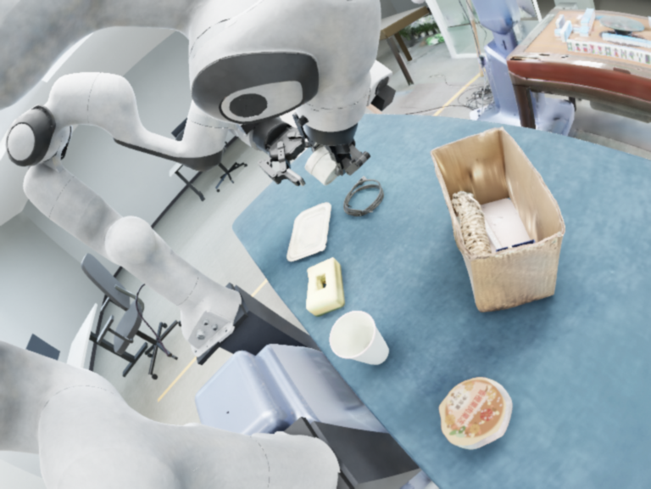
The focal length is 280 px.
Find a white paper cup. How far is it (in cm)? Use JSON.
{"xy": [354, 327], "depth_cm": 43.3}
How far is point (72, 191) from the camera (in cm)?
40.5
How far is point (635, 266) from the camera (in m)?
0.244
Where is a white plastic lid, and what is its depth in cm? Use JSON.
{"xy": [308, 231], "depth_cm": 76.2}
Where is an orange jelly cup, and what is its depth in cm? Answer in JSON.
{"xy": [489, 406], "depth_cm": 25.4}
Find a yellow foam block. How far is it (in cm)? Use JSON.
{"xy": [325, 300], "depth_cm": 53.0}
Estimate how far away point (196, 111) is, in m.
0.479
